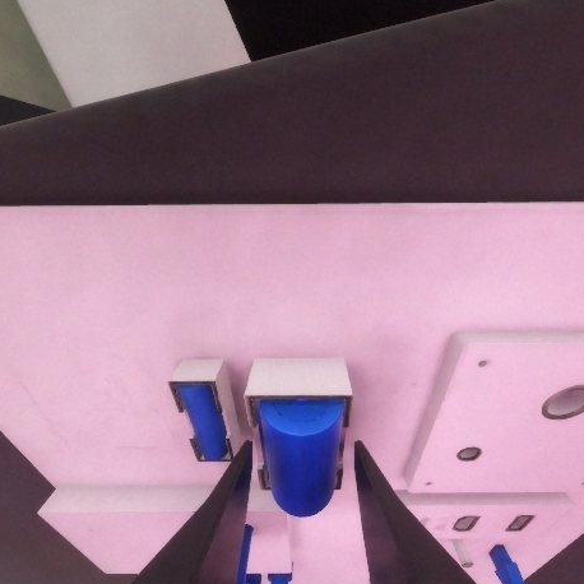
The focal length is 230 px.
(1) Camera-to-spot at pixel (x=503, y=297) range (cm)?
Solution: roughly 8.5 cm
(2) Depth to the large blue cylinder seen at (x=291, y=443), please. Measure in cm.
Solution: roughly 7.5 cm
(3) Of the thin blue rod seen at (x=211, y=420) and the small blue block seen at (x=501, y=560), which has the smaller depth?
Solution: the thin blue rod
